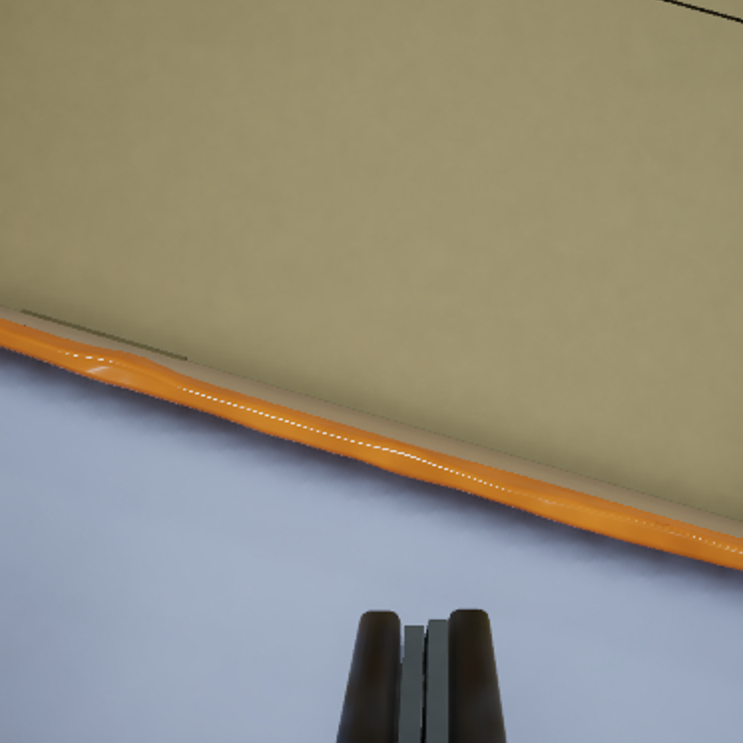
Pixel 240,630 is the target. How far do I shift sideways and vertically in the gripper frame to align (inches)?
1.9 inches to the left, then 3.4 inches down.
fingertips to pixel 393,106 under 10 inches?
Yes.
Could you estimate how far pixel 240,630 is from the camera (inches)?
Around 9.3 inches.
